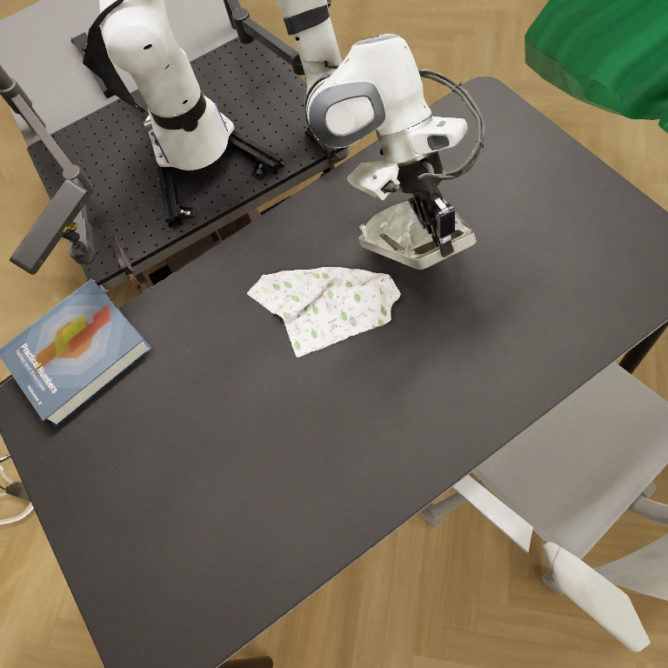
Can you tell how far the white cloth at pixel column 367, row 302 is from the camera in m? Format: JSON
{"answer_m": 1.2}
Looking at this photo, what's the depth of the blue book at pixel column 43, row 365 in m? Format: JSON
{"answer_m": 1.2}
Let me know the depth of pixel column 104, row 100. Use m. Format: JSON
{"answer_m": 1.6}
How much distance separates the camera from pixel column 211, row 68 in m? Format: JSON
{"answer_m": 1.5}
Between pixel column 152, row 158 and pixel column 481, row 325, which is further from where the shot was taken? Format: JSON
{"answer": "pixel column 152, row 158"}
